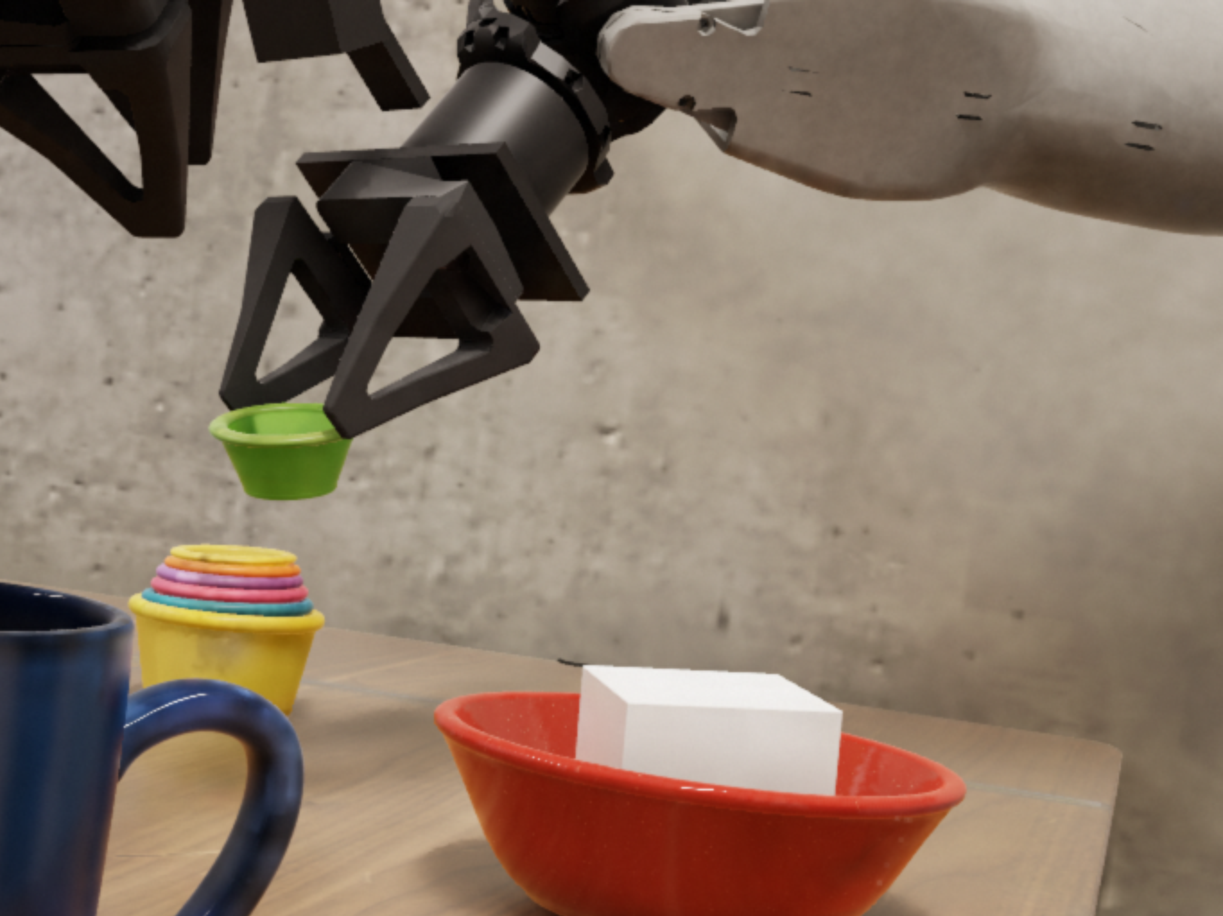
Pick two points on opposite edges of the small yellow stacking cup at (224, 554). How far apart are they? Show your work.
Physical size ≈ 5.5 cm
Edges: (170, 550), (295, 560)
Size in pixels = √((295 - 170)² + (560 - 550)²) = 125 px
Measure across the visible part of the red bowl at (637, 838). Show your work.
Physical size ≈ 12.9 cm
Edges: (470, 796), (909, 862)
Size in pixels = √((909 - 470)² + (862 - 796)²) = 444 px
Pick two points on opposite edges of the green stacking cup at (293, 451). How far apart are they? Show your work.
Physical size ≈ 4.0 cm
Edges: (225, 451), (347, 451)
Size in pixels = 347 - 225 = 122 px
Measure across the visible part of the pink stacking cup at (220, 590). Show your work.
Physical size ≈ 6.7 cm
Edges: (152, 586), (306, 597)
Size in pixels = √((306 - 152)² + (597 - 586)²) = 154 px
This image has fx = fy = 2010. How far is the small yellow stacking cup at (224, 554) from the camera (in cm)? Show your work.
Distance = focal length × physical size / size in pixels = 2010 × 5.5 / 125 = 88.4 cm
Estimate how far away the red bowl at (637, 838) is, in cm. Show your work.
Distance = focal length × physical size / size in pixels = 2010 × 12.9 / 444 = 58.4 cm
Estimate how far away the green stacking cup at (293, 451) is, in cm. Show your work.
Distance = focal length × physical size / size in pixels = 2010 × 4.0 / 122 = 65.9 cm
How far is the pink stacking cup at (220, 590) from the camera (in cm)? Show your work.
Distance = focal length × physical size / size in pixels = 2010 × 6.7 / 154 = 87.4 cm
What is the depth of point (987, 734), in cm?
111.1
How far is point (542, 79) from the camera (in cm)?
72.1
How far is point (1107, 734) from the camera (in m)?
1.131
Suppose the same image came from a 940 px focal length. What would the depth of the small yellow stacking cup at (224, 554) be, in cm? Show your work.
Distance = focal length × physical size / size in pixels = 940 × 5.5 / 125 = 41.4 cm
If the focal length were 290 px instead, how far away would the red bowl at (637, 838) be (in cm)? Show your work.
Distance = focal length × physical size / size in pixels = 290 × 12.9 / 444 = 8.4 cm
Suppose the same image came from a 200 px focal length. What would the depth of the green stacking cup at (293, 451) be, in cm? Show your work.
Distance = focal length × physical size / size in pixels = 200 × 4.0 / 122 = 6.6 cm
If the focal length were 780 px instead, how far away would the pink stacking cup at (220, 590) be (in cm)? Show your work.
Distance = focal length × physical size / size in pixels = 780 × 6.7 / 154 = 33.9 cm
